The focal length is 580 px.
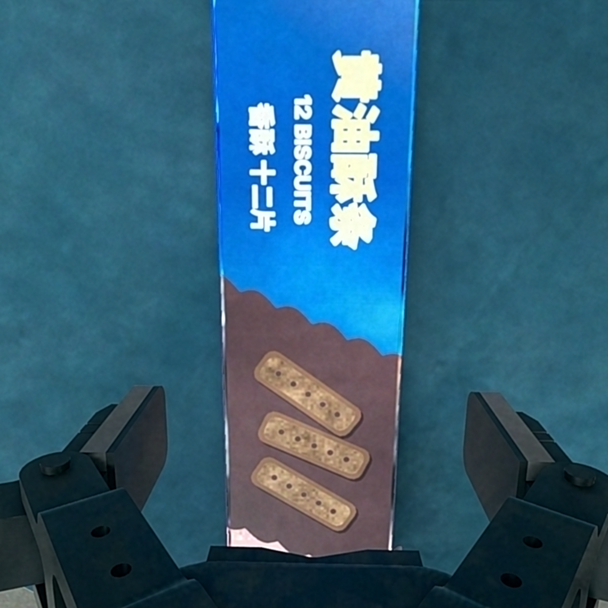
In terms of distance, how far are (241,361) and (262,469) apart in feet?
0.12

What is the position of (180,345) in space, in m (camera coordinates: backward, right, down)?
(-0.220, -0.047, 0.016)

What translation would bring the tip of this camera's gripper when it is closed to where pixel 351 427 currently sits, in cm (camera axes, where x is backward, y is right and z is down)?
(-2.5, 1.2, 0.8)

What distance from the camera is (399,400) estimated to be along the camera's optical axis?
17.3 cm

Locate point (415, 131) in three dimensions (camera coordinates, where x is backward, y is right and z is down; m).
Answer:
(-0.199, 0.039, -0.060)

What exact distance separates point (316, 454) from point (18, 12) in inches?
6.91

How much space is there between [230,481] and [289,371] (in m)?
0.04

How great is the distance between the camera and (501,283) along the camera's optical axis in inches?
8.33

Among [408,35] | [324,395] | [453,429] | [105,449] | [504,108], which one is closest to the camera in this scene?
[105,449]

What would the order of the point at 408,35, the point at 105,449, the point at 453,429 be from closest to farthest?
the point at 105,449 < the point at 408,35 < the point at 453,429

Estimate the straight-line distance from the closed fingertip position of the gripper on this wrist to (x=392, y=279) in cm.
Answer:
4.5

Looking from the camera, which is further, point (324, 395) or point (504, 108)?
point (504, 108)

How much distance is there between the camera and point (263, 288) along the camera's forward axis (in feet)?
0.54

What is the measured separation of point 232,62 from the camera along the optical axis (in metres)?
0.15

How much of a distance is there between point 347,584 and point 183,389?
15.7cm

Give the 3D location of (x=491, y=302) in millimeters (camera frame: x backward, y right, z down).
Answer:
(-213, 69, -1)

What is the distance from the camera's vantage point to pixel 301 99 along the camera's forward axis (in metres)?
0.15

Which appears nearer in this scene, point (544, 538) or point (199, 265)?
point (544, 538)

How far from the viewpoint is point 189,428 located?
0.23 metres

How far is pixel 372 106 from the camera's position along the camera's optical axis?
153 millimetres

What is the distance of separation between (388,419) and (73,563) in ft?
0.38

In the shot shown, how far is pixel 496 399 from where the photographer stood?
0.14 meters

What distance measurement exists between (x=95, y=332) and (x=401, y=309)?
12.1 cm

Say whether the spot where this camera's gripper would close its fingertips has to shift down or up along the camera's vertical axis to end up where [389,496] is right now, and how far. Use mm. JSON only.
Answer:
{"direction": "down", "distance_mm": 31}

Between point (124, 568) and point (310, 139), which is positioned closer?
point (124, 568)

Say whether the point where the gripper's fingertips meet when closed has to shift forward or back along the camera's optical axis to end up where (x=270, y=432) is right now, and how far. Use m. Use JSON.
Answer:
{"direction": "forward", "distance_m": 0.026}

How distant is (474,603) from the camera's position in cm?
6.4
